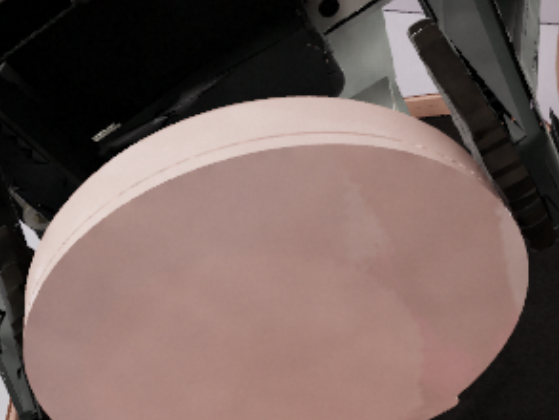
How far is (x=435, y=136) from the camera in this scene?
0.263 feet

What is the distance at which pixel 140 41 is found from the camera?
0.15m

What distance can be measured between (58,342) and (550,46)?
2.799ft

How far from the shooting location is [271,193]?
2.90 inches

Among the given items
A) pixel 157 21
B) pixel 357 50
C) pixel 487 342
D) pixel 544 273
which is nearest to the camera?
pixel 487 342

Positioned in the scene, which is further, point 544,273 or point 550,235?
point 544,273

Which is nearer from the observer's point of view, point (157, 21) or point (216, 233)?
point (216, 233)

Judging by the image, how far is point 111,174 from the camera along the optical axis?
7.5 centimetres

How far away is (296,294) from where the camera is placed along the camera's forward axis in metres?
0.08

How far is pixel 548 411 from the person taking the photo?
18.42 inches

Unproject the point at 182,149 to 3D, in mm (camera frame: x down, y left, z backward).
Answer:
(-6, 9, -72)

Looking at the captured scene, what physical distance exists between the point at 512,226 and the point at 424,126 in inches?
0.57

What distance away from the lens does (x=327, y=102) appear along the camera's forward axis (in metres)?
0.08

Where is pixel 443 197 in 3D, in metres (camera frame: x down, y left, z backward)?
(-0.001, -0.016, -0.079)

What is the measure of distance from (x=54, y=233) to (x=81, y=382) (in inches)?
0.77

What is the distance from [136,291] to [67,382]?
0.054ft

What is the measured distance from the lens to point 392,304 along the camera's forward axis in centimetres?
8.9

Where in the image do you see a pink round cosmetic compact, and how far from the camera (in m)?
(214, 342), 0.087 m
